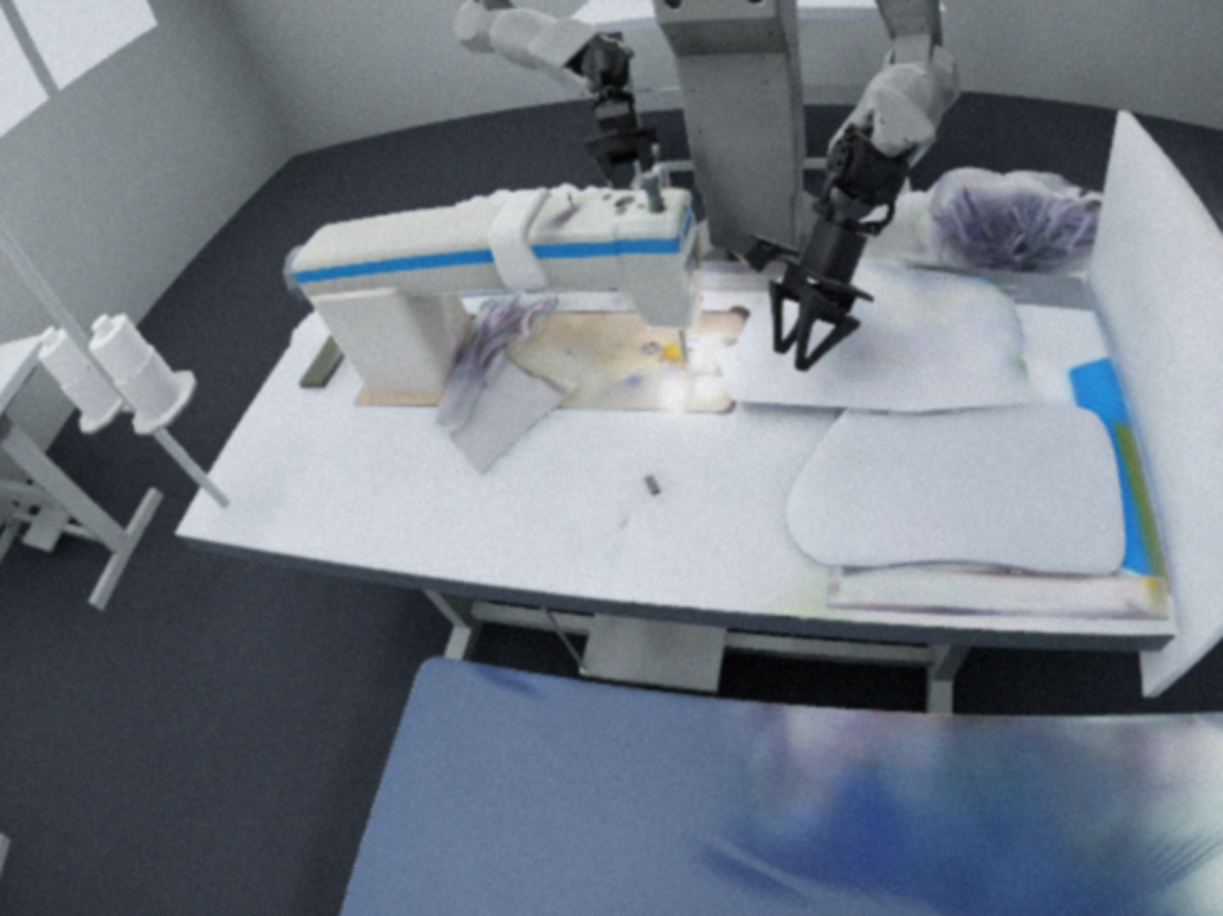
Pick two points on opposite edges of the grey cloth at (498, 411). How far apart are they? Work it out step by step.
Real size ≈ 13.5 cm
Opposite edges: (458, 447), (539, 375)
Size in pixels = √((539 - 458)² + (447 - 375)²) = 108 px
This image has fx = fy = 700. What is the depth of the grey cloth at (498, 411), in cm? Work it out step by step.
Distance from the camera = focal length · real size / size in pixels = 700 · 13.5 / 108 = 87.5 cm
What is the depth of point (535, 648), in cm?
145.2
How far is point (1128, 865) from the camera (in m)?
0.431
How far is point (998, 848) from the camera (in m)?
0.474
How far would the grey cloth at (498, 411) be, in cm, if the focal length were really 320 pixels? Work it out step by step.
Distance from the camera = focal length · real size / size in pixels = 320 · 13.5 / 108 = 40.0 cm
